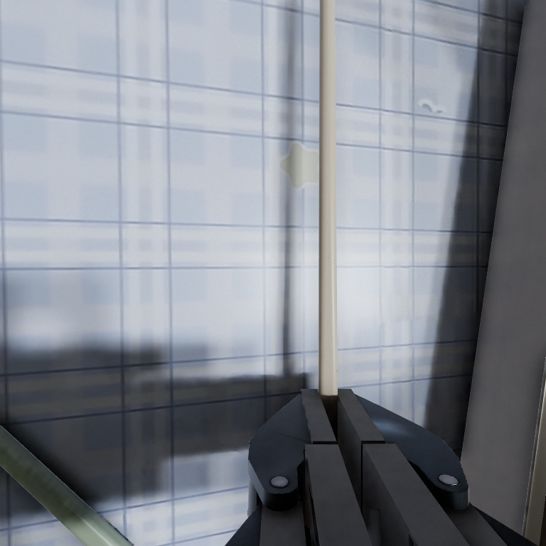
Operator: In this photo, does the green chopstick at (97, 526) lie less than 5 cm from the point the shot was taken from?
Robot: nope
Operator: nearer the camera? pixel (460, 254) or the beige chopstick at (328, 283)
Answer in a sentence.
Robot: The nearer to the camera, of pixel (460, 254) and the beige chopstick at (328, 283), is the beige chopstick at (328, 283).
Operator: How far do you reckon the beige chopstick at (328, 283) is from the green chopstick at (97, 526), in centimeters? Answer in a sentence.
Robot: distance from the beige chopstick at (328, 283) to the green chopstick at (97, 526) is roughly 11.3 cm
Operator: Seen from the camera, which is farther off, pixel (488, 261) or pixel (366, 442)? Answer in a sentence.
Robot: Given pixel (488, 261) and pixel (366, 442), the farther one from the lens is pixel (488, 261).
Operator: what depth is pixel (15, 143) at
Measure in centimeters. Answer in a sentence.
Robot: Pixel (15, 143) lies at roughly 10.9 cm from the camera.
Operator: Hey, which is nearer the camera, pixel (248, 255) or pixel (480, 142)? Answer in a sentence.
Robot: From the camera's viewpoint, the closer of pixel (248, 255) and pixel (480, 142) is pixel (248, 255).
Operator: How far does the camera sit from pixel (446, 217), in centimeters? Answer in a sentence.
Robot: The z-distance from the camera to pixel (446, 217) is 15.3 cm.
